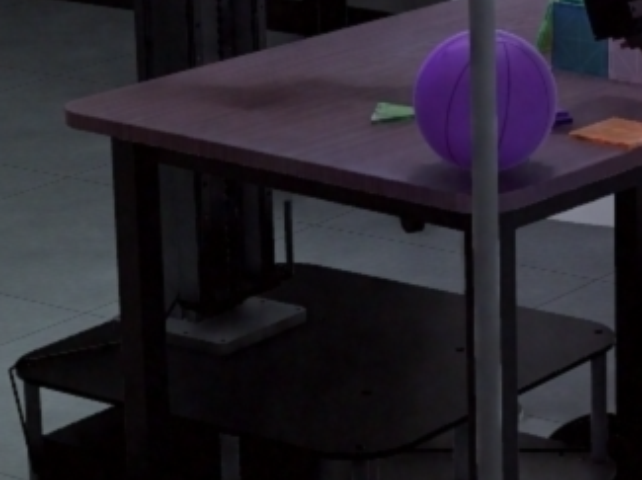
which one is more distant the orange square tile @ [611, 127] or the spot at pixel [611, 390] The spot at pixel [611, 390]
At what distance from the camera does the spot at pixel [465, 160] appear in m? Around 2.78 meters
What depth does the camera see the spot at pixel [155, 245] at in m? Around 3.18 meters
What is the distance between the camera and the spot at pixel [396, 443] in m? Around 3.36 meters
